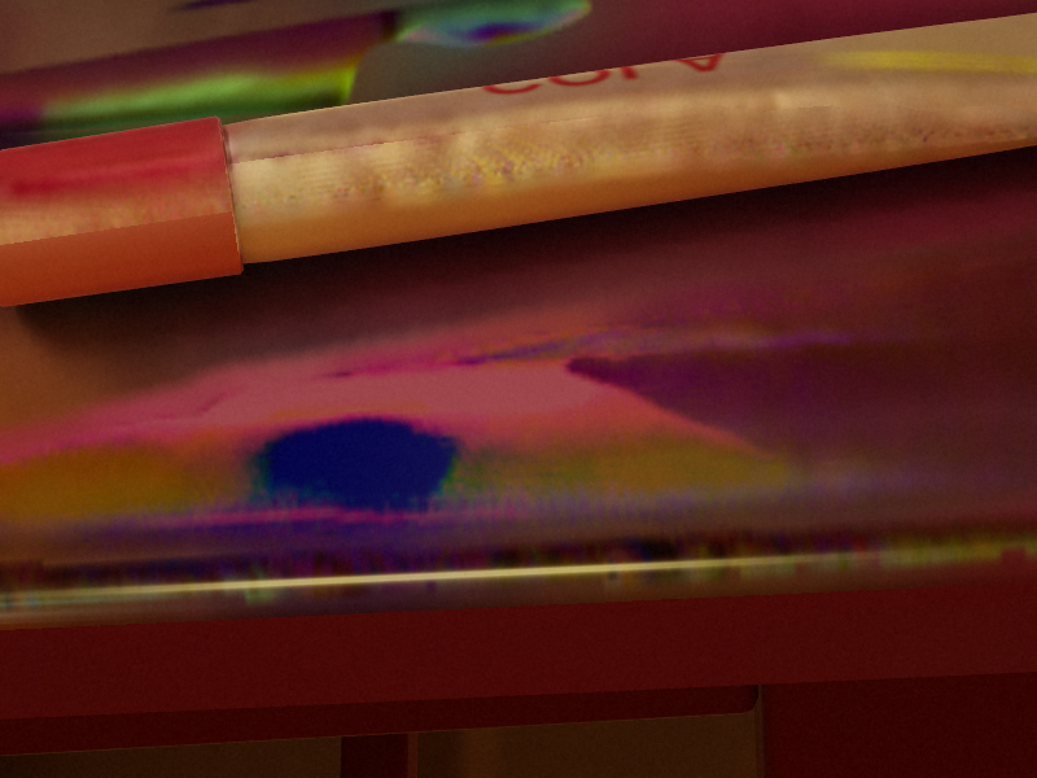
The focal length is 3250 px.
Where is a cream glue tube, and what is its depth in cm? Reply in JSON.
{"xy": [319, 191], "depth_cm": 44.5}
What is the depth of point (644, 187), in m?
0.453
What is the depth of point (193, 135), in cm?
44.6
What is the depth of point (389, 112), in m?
0.451
